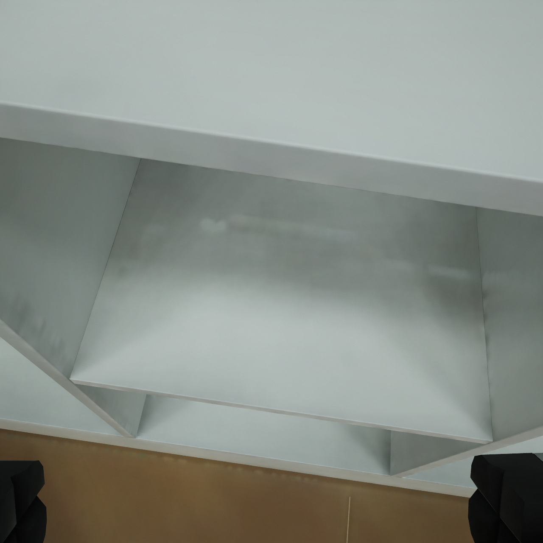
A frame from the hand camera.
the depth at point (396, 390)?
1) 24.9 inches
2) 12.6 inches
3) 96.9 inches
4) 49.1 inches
2
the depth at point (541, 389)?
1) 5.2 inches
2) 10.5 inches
2
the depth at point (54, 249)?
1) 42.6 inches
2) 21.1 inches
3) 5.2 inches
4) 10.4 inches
4
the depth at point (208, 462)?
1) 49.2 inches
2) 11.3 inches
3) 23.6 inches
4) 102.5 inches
3
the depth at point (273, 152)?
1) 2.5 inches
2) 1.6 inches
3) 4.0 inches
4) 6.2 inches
3
